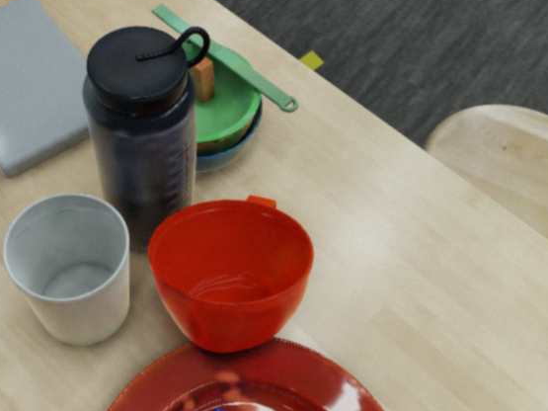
Operator: I need the length of the white cup near (65,261). (in inches)
Robot: 5.3
Operator: What depth does the camera see the white cup near (65,261) at (inches)?
Robot: 23.3
Operator: Depth to the green utensil near (239,68), please. (in inches)
Robot: 25.6
Operator: The large red cup near (231,265) width (inches)?
Robot: 5.4
Operator: Check whether the white cup near (65,261) measures more than 2 inches from side to side. Answer yes or no.
Robot: Yes.
